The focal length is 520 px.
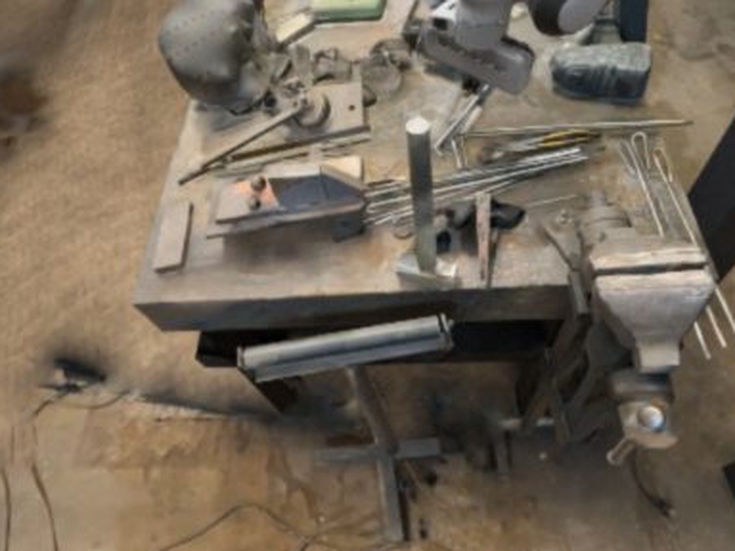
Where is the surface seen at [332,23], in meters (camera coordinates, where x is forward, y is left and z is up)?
(1.385, 0.101, 0.697)

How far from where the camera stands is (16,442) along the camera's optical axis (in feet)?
6.100

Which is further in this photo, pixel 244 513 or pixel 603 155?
pixel 244 513

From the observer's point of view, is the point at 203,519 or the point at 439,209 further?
the point at 203,519

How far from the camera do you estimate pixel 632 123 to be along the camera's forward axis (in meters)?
1.084

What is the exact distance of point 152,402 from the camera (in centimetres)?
187.6

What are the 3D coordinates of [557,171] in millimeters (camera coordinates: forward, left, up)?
(1058, -375, 213)

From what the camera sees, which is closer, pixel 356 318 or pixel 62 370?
pixel 356 318

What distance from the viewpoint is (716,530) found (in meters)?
1.520

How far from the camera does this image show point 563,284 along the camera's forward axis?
939 millimetres

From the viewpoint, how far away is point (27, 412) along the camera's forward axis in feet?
6.277

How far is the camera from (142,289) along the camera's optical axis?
1.042 metres

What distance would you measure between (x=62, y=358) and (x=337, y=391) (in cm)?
112.8

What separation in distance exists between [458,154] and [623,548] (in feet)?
3.880

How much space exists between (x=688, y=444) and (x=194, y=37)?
5.839 feet

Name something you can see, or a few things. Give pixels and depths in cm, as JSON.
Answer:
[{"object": "curved grey riveted shell", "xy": [217, 56], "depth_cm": 121.3}]

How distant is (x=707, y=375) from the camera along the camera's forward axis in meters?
1.714

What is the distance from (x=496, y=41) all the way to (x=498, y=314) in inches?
19.86
